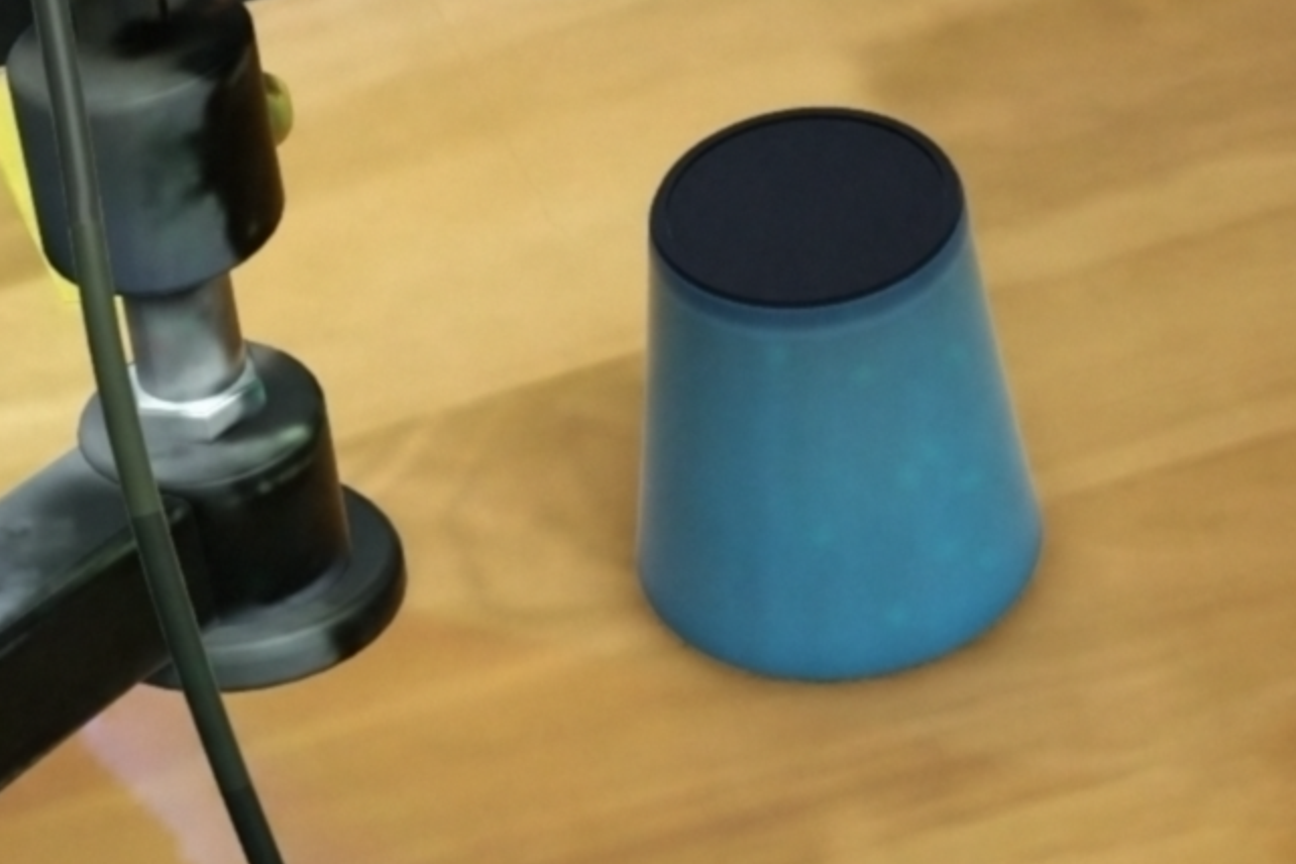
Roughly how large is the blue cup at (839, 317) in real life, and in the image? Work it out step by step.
Real size ≈ 10.6 cm
Edge pixels: (839, 106), (839, 679)
Size in pixels = 679 - 106 = 573 px
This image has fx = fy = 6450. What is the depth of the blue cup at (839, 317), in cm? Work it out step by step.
Depth = focal length · real size / size in pixels = 6450 · 10.6 / 573 = 119.3 cm
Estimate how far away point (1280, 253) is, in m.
1.280
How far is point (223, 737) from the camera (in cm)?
80.9
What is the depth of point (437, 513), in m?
1.263
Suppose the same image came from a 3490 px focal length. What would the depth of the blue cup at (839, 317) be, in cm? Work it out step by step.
Depth = focal length · real size / size in pixels = 3490 · 10.6 / 573 = 64.6 cm
